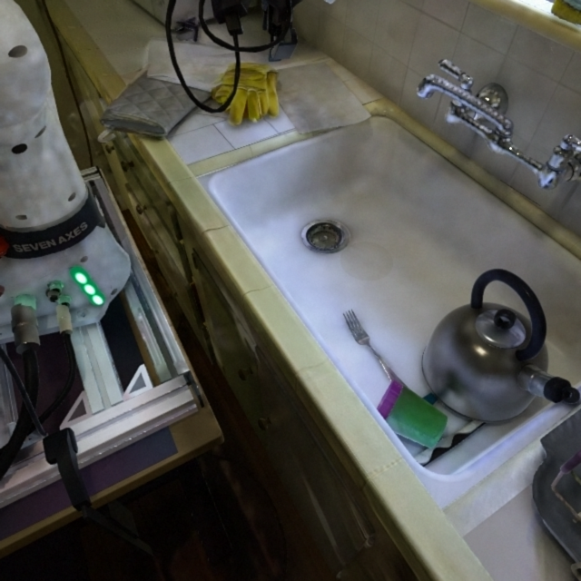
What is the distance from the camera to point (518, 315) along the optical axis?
2.355ft

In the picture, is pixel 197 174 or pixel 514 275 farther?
pixel 197 174

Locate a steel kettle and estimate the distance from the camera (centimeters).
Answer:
[503,396], 67.6 centimeters

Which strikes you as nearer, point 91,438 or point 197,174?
point 91,438

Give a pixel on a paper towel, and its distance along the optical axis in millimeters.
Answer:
[312,93], 1052 millimeters

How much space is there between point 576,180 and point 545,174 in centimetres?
8.3

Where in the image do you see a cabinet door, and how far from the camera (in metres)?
(290, 460), 0.974 metres

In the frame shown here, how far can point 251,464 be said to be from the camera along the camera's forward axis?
4.673 ft

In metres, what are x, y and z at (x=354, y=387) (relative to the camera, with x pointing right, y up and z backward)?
(0.090, -0.135, -0.621)

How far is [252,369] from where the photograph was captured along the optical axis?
0.933 metres

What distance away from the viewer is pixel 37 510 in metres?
0.494

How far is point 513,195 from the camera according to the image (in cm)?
84.2

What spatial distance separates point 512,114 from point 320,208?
45.2cm

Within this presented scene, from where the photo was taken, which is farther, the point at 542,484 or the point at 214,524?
the point at 214,524

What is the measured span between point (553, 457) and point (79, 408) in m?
0.564

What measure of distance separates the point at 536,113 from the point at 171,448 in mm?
775

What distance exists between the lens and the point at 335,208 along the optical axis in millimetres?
1084

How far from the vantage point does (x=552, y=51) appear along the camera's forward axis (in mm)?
687

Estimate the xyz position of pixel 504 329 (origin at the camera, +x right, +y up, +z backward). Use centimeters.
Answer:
(33.0, -6.0, -68.4)

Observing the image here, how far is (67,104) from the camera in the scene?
65.99 inches

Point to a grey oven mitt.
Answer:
(142,93)
